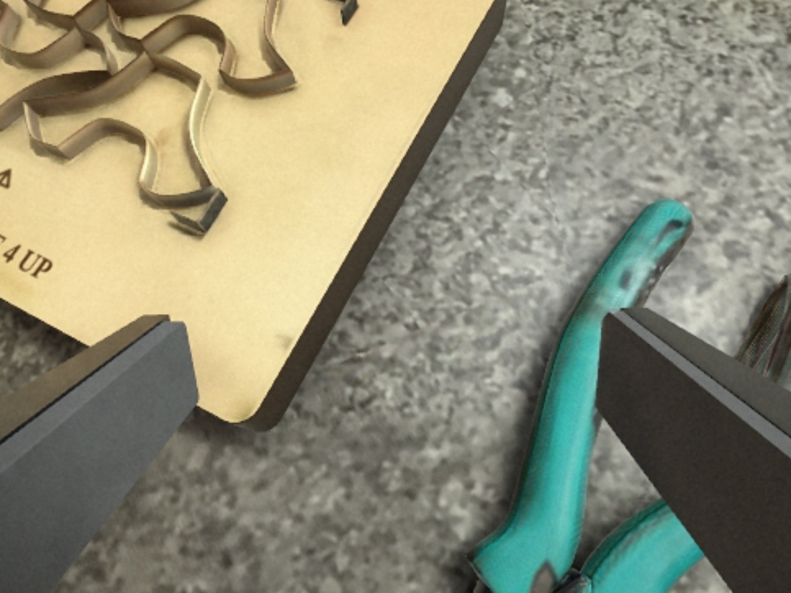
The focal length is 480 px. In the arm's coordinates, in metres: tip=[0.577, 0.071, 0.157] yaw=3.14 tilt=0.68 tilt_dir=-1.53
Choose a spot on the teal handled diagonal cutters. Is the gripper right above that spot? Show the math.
Teal handled diagonal cutters: at (519, 565)
Going straight down, the gripper lands at: (406, 413)
Error right in the picture ≈ 0.026 m
Error up in the picture ≈ -0.037 m
Picture right, in the arm's axes = (cos(yaw), sin(yaw)) = (cos(3.14), sin(3.14)) = (-1.000, 0.002)
Picture up, in the arm's axes = (-sin(yaw), cos(yaw)) = (-0.002, -1.000)
Move = error right · picture right + error up · picture up = 0.026 · (-1.000, 0.002) + (-0.037) · (-0.002, -1.000) = (-0.026, 0.037) m
New position = tip + move = (0.577, 0.071) + (-0.026, 0.037) = (0.551, 0.108) m
Length of the move = √((-0.026)² + 0.037²) = 0.045 m
Lined up (within 0.02 m)? 0.045 ≥ 0.02, so no
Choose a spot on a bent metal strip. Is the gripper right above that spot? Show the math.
Bent metal strip: at (203, 225)
Going straight down, the gripper lands at: (406, 413)
Error right in the picture ≈ -0.054 m
Error up in the picture ≈ 0.049 m
Picture right, in the arm's axes = (cos(yaw), sin(yaw)) = (cos(3.14), sin(3.14)) = (-1.000, 0.002)
Picture up, in the arm's axes = (-sin(yaw), cos(yaw)) = (-0.002, -1.000)
Move = error right · picture right + error up · picture up = -0.054 · (-1.000, 0.002) + 0.049 · (-0.002, -1.000) = (0.054, -0.049) m
New position = tip + move = (0.577, 0.071) + (0.054, -0.049) = (0.631, 0.022) m
Length of the move = √(0.054² + (-0.049)²) = 0.073 m
Lined up (within 0.02 m)? 0.073 ≥ 0.02, so no
